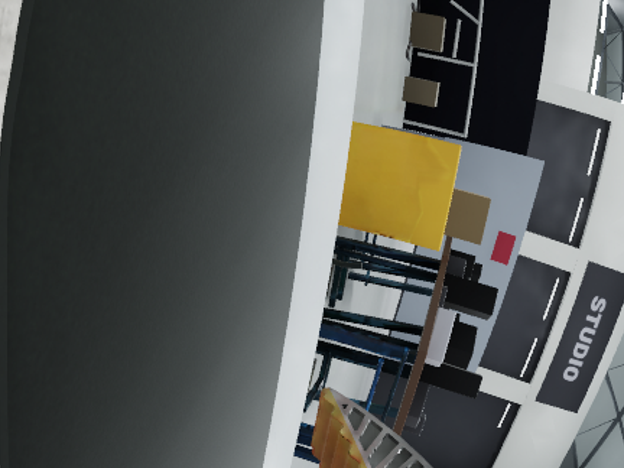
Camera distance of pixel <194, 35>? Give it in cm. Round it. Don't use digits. Twenty-seven centimetres
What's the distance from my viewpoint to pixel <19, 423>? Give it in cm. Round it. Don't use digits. Nineteen centimetres
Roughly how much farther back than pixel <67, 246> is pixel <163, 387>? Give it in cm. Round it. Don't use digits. Twelve centimetres
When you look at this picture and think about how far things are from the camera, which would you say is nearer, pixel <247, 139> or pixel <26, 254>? Pixel <26, 254>
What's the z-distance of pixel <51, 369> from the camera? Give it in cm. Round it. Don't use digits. Twenty-one centimetres
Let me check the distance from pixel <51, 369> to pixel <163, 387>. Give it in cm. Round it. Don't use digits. Twelve centimetres
